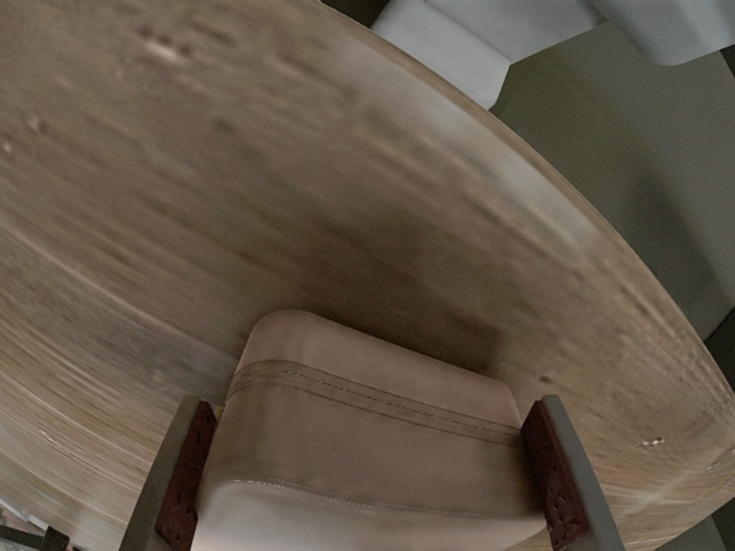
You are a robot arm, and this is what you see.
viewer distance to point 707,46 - 18 cm
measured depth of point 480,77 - 43 cm
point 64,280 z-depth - 10 cm
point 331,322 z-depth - 10 cm
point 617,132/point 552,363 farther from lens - Point 617,132
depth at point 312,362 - 9 cm
